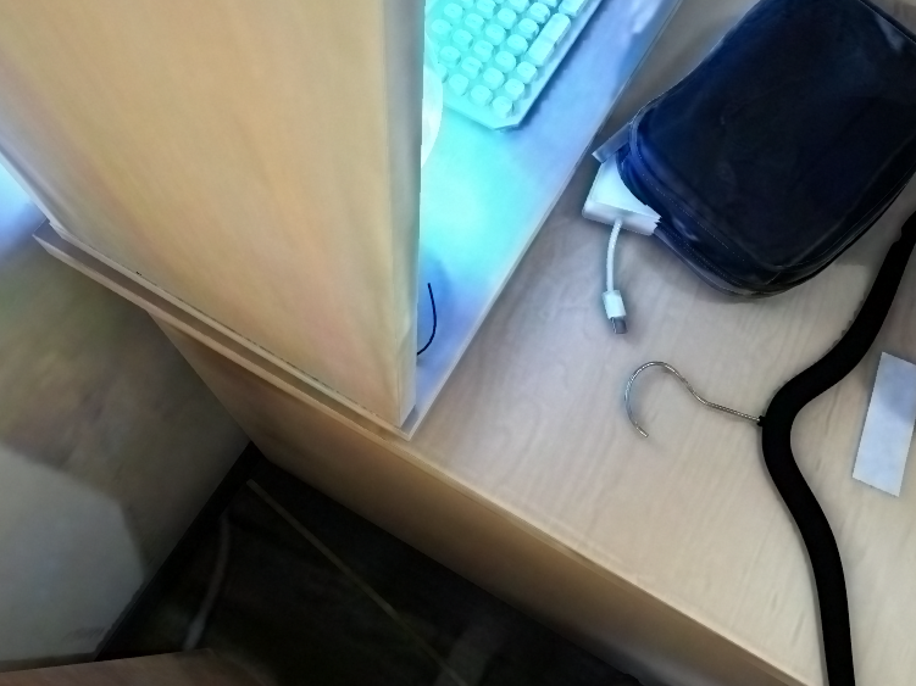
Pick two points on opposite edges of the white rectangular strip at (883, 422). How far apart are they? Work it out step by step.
Real span ~ 3.1 cm
Edge pixels: (866, 418), (913, 429)
Apparent span = sqrt((913 - 866)**2 + (429 - 418)**2) = 48 px
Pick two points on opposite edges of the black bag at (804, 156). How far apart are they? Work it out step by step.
Real span ~ 16.0 cm
Edge pixels: (709, 52), (870, 228)
Apparent span = sqrt((870 - 709)**2 + (228 - 52)**2) = 239 px
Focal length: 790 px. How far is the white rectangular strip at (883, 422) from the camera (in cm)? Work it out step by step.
Depth = focal length * real span / apparent span = 790 * 3.1 / 48 = 51.0 cm
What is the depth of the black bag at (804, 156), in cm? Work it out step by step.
Depth = focal length * real span / apparent span = 790 * 16.0 / 239 = 52.9 cm
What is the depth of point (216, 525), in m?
1.163
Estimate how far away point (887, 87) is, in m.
0.532
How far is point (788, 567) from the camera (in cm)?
46.8
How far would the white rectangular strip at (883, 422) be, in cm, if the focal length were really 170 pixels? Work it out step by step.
Depth = focal length * real span / apparent span = 170 * 3.1 / 48 = 11.0 cm
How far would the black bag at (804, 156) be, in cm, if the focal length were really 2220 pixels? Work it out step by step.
Depth = focal length * real span / apparent span = 2220 * 16.0 / 239 = 148.6 cm
